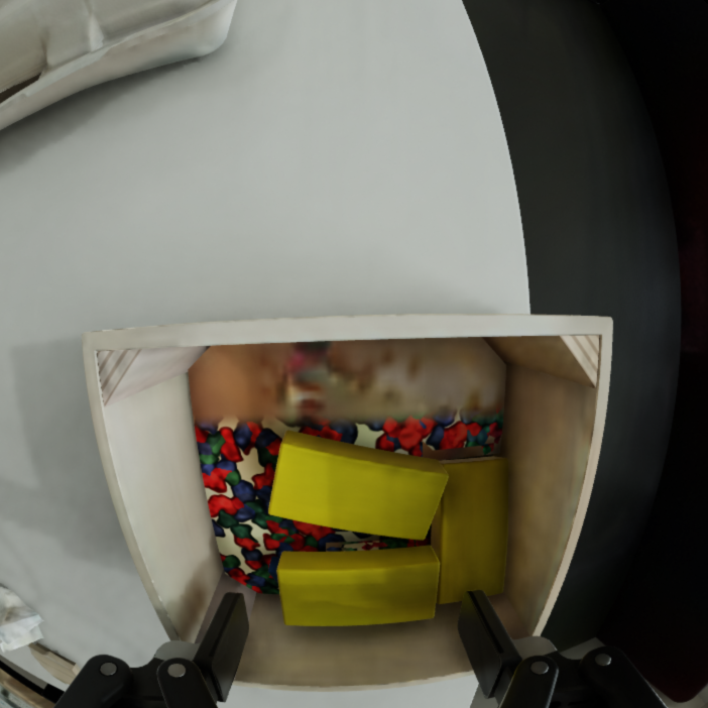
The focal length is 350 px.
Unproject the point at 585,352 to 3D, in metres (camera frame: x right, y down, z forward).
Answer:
(0.057, 0.000, 0.073)

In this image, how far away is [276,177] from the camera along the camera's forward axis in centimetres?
12.2

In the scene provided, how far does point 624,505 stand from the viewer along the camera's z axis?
450 mm

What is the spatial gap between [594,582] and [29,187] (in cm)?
92.6

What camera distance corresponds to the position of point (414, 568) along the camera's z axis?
4.25 inches

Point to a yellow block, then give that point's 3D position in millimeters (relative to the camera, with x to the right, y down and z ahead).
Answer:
(378, 583), at (9, 83, 107)

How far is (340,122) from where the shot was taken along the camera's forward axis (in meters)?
0.120

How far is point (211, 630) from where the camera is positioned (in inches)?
2.91

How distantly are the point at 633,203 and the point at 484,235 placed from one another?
1.673ft

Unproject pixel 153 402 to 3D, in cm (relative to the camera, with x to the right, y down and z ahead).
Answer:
(-6.2, 1.5, 9.4)

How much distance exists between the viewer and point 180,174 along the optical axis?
0.391 feet

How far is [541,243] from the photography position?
1.283 ft

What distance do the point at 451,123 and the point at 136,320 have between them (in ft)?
0.517

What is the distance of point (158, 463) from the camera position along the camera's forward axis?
0.093 meters

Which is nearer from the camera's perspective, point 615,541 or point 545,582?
point 545,582

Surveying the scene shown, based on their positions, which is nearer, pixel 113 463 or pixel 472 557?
pixel 113 463

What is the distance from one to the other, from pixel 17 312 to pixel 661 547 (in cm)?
92.6
